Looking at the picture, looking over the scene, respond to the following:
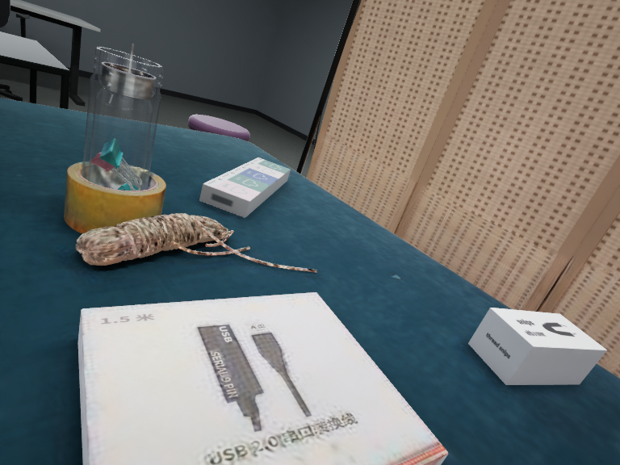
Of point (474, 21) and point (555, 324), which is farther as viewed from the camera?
point (474, 21)

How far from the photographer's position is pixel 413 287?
534 millimetres

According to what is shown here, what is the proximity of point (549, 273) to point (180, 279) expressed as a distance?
37.24 inches

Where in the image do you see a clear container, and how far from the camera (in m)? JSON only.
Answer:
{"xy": [119, 123], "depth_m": 0.365}

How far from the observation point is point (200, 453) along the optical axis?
19.3cm

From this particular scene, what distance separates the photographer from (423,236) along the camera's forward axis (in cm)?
119.8

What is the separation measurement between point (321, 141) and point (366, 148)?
0.688ft

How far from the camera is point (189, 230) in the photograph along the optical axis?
0.410 meters

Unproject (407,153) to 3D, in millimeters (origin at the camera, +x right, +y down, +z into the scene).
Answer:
(325, -263, 1221)

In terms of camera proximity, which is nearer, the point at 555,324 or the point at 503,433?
the point at 503,433

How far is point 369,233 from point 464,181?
22.10 inches

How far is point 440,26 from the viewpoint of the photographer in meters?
1.117

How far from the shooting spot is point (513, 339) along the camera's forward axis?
38.9 cm

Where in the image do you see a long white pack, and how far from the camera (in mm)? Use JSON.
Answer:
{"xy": [227, 193], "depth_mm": 558}

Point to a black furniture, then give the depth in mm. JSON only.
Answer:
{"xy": [26, 50], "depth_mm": 1146}

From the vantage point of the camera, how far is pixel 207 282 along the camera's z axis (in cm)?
38.7

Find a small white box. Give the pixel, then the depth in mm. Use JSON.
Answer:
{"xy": [551, 345], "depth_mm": 384}

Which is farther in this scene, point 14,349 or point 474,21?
point 474,21

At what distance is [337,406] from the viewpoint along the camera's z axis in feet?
0.822

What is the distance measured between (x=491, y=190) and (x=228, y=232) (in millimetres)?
854

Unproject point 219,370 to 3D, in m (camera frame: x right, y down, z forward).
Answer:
(-0.061, 0.093, 0.246)
